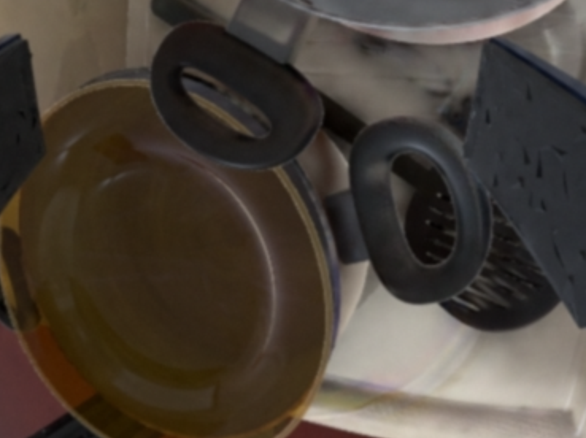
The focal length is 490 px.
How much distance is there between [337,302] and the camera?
20.7 centimetres

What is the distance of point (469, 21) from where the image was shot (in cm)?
15.4

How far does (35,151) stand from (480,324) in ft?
0.78

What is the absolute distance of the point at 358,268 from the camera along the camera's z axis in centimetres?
25.0

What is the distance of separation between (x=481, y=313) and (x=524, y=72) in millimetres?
207

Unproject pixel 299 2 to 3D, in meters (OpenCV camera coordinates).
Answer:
(0.003, -0.083, 0.174)

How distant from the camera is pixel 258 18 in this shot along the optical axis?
18.7cm

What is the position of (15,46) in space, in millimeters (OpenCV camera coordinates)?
(-50, -29, 73)

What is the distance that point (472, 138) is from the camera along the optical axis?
9.3 centimetres

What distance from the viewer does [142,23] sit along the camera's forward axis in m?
0.32

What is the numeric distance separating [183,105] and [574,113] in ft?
0.55

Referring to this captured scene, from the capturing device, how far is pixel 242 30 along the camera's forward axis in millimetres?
191

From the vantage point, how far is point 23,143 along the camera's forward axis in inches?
3.16
